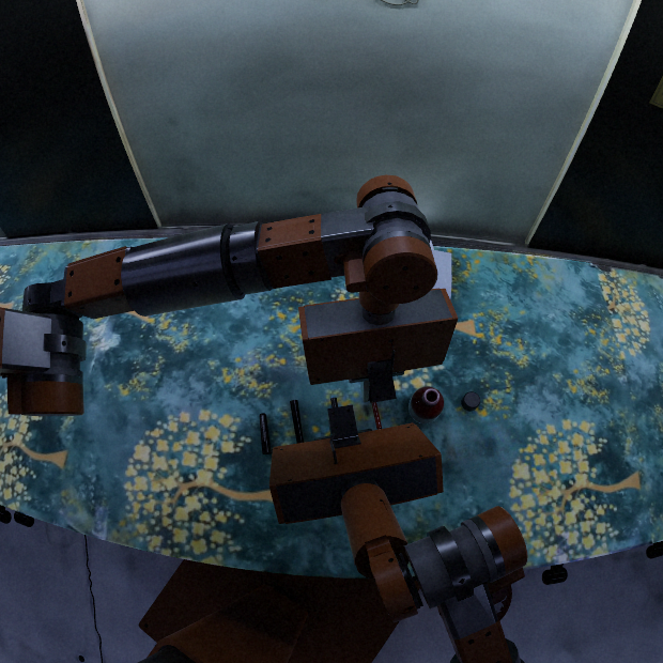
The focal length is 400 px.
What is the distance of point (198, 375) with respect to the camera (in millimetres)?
568

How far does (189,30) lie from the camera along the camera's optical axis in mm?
390

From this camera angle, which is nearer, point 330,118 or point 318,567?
point 318,567

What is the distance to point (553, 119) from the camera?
0.46 m

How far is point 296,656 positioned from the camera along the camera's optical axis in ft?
2.58

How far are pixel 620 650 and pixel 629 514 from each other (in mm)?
1170

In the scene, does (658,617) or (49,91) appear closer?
(49,91)

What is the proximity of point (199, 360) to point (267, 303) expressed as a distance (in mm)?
141

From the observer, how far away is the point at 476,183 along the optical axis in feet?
1.93

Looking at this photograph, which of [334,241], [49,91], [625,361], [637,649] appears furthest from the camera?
[637,649]

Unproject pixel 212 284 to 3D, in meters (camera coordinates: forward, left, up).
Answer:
(0.267, 0.082, 0.032)

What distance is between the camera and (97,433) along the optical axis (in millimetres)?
521

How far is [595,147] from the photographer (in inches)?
18.66

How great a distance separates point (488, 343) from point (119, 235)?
2.330 ft

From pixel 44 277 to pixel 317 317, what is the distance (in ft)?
2.11

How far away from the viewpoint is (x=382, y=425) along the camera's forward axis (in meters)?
0.53

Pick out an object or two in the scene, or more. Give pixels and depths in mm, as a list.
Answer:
- red ink bottle (428,396): 511 mm

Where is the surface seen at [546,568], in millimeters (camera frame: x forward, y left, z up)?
(1069, -726, -823)
